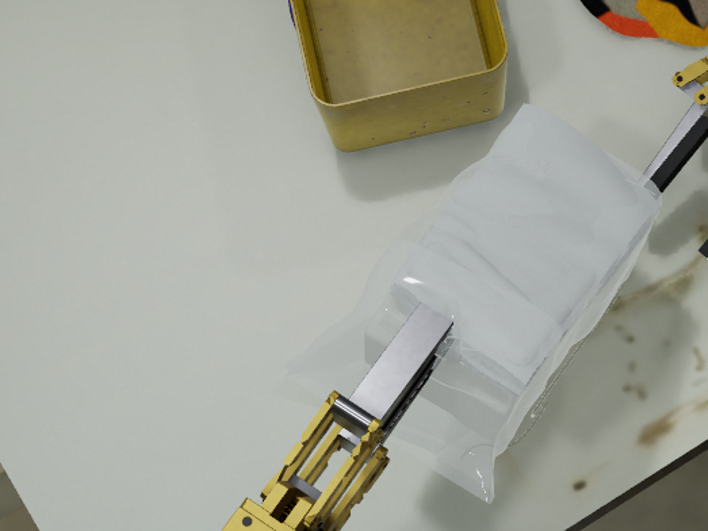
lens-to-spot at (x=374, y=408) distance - 1.24 meters
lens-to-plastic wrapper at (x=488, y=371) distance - 1.26 meters
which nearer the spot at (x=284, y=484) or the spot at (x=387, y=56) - the spot at (x=284, y=484)
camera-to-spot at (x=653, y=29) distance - 1.56 meters
